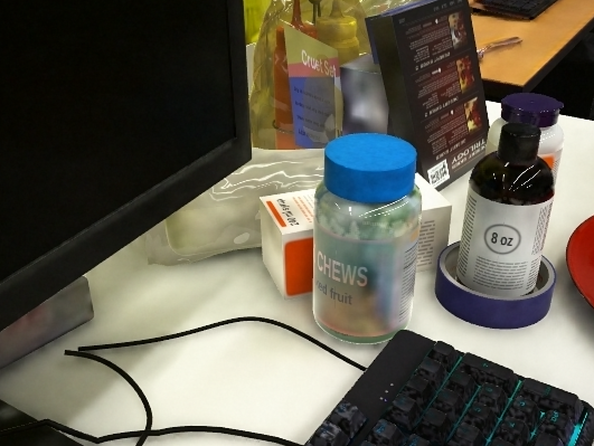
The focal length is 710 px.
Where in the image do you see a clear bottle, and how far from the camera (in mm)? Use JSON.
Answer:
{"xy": [354, 273], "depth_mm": 461}

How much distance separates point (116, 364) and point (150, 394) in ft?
0.129

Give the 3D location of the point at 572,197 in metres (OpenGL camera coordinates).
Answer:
(0.266, 0.025, -0.683)

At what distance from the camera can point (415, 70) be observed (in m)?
0.656

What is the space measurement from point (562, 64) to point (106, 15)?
5.974 ft

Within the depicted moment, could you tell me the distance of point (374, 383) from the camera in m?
0.429

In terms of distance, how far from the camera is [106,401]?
1.464ft

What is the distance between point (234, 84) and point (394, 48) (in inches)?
10.06

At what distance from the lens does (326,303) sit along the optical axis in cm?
48.7

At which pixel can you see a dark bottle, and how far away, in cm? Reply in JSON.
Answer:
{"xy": [503, 192], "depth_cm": 47.7}

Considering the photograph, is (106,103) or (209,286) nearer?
(106,103)

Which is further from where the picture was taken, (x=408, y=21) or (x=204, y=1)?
(x=408, y=21)

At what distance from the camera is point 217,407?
442mm

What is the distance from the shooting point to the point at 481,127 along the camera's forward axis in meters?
0.747

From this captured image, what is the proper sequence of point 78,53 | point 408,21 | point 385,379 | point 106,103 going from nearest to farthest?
point 78,53 < point 106,103 < point 385,379 < point 408,21

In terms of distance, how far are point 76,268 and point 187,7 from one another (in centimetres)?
14.8

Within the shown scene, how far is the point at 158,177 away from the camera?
385 millimetres

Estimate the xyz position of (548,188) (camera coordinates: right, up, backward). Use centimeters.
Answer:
(17.1, 2.3, -48.0)

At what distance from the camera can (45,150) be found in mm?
310
